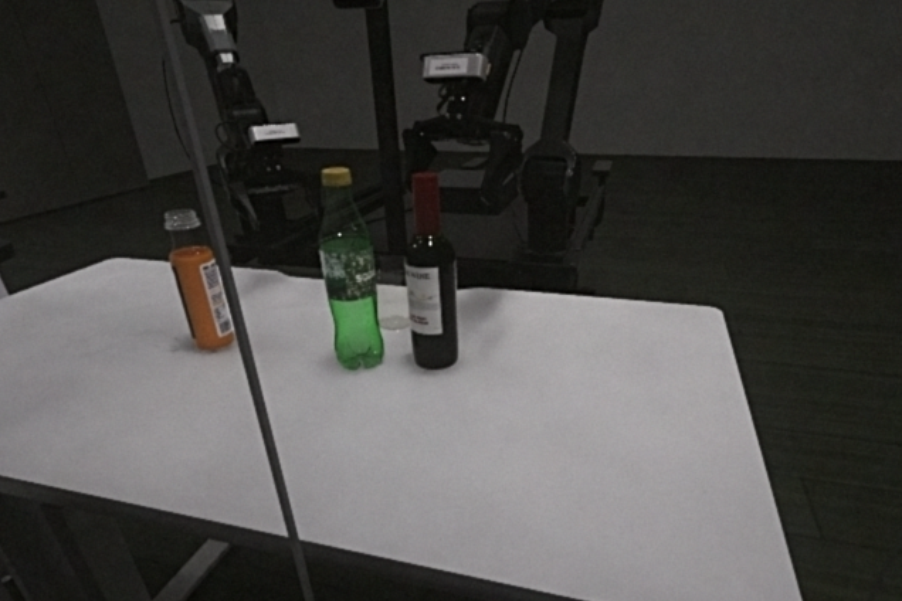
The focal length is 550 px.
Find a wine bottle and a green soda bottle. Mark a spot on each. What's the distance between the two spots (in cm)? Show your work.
Wine bottle: at (427, 346), depth ≈ 68.8 cm
Green soda bottle: at (348, 233), depth ≈ 62.5 cm
Gap across the image ≈ 15.2 cm
Depth gap = 68.8 − 62.5 = 6.3 cm
Total distance = √(gap across the image² + depth gap²) = √(15.2² + 6.3²) = 16.5 cm
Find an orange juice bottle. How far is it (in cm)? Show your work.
Location: (187, 274)
Opposite edges: (179, 210), (215, 349)
Apparent size = √((215 − 179)² + (349 − 210)²) = 144 px
True size ≈ 18.9 cm
Distance = focal length × true size / apparent size = 550 × 18.9 / 144 = 72.2 cm
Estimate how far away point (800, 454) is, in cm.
173.0
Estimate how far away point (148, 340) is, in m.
0.80
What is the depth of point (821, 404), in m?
1.98
